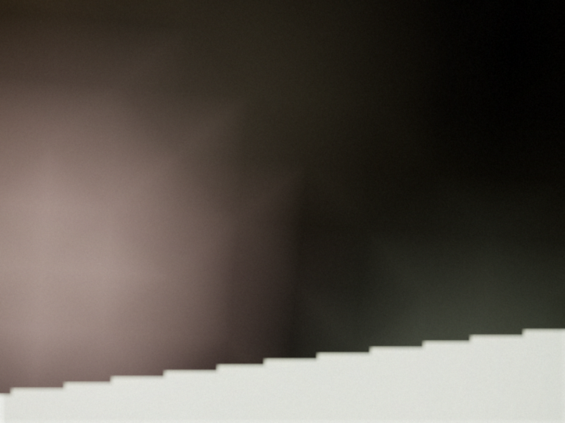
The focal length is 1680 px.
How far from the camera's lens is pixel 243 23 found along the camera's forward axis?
479 mm

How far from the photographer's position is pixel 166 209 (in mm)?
488

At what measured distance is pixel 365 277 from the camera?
1.628 ft

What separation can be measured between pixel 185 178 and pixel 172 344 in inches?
1.97

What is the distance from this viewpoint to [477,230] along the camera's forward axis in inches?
19.51

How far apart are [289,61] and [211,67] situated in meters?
0.022

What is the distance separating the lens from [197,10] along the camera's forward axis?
0.478 meters

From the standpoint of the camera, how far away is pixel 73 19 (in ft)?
1.561

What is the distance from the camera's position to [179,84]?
481mm

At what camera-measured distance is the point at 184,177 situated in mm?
487

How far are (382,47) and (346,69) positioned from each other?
12 millimetres

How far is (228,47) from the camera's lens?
1.575ft

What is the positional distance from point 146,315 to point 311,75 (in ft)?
0.281

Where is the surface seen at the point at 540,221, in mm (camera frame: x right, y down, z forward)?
(76, 3, 496)

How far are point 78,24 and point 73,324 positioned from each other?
0.288 feet

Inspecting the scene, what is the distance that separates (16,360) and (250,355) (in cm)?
6.9

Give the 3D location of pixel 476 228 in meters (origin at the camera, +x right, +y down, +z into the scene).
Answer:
(0.057, 0.005, 0.495)

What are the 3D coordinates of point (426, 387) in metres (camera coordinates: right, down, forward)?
(0.043, 0.053, 0.504)
